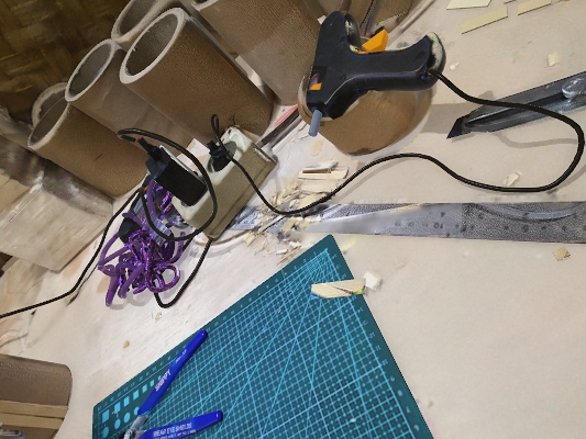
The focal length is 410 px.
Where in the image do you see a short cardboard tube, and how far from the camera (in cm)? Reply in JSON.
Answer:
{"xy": [380, 125], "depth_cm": 32.0}

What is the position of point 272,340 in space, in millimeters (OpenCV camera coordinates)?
(-16, 95, 320)

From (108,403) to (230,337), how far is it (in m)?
0.161

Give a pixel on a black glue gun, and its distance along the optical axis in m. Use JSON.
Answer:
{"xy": [351, 69], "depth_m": 0.298}

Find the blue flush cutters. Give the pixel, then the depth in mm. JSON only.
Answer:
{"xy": [186, 430], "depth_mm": 322}

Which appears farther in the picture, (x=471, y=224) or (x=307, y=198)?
(x=307, y=198)

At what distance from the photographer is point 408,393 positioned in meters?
0.243

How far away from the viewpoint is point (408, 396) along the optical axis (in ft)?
0.795

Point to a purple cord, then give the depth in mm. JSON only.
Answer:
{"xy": [156, 251], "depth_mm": 421}

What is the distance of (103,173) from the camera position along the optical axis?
21.78 inches

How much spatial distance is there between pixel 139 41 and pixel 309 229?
0.268 m

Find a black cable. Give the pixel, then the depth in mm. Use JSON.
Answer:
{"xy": [210, 221], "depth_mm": 372}

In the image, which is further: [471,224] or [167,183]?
[167,183]

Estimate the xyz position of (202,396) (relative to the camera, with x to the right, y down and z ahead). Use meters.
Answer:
(-0.074, 0.146, 0.337)

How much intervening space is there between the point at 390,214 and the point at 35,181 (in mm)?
449

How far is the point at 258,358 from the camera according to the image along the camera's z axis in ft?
1.051

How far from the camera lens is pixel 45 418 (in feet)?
1.392

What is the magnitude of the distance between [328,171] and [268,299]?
4.85 inches

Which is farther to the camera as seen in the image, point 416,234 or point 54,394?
point 54,394

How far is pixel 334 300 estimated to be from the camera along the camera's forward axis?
0.303 metres

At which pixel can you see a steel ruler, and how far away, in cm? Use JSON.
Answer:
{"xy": [361, 220], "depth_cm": 32.1}

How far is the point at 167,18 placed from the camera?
40.7cm

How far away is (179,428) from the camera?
1.073 feet
